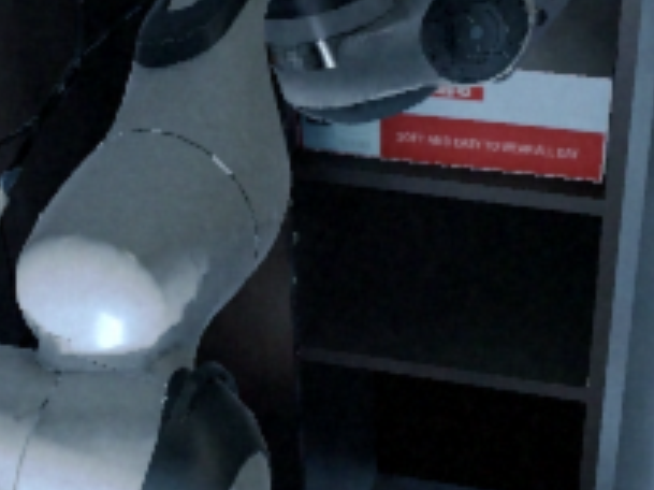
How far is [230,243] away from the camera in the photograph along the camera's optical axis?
2.816ft

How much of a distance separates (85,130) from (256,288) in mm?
234

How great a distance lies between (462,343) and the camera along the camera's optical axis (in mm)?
1703

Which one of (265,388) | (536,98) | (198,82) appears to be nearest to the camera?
(198,82)

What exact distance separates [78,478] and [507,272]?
3.484 ft

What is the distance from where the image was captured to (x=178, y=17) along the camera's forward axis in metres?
0.925

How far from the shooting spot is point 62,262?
2.656 feet

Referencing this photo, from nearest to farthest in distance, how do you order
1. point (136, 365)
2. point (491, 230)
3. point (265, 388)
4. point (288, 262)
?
point (136, 365)
point (288, 262)
point (265, 388)
point (491, 230)

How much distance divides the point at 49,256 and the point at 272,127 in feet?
0.555

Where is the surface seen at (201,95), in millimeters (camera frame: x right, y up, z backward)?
(-69, 82, -899)

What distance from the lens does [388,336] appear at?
1.716 m

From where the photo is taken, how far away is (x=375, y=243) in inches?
72.91

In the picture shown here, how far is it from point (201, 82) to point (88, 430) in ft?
0.704

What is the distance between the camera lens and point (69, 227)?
2.673ft

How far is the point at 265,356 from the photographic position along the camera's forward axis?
1.703 meters

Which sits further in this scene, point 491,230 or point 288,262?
point 491,230

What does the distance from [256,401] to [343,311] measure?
5.30 inches

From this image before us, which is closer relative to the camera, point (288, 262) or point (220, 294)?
point (220, 294)

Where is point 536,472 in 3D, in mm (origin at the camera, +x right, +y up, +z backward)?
(277, -301, -2157)

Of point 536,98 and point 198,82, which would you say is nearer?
point 198,82

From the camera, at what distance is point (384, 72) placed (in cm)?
105.8

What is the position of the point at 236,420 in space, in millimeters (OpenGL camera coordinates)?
(-45, -88, -812)

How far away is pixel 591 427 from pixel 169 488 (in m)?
0.951
